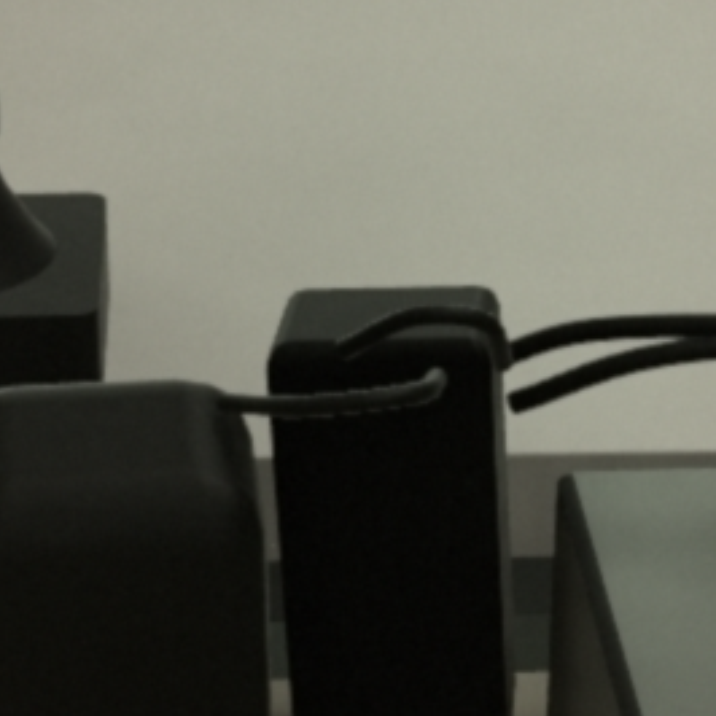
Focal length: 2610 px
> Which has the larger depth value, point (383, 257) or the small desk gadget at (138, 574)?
point (383, 257)
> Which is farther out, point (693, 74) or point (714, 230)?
point (693, 74)
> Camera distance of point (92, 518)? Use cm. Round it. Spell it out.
forty-four centimetres
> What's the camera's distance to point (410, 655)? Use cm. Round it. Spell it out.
forty-eight centimetres
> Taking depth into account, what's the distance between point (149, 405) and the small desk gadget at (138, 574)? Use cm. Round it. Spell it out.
three centimetres
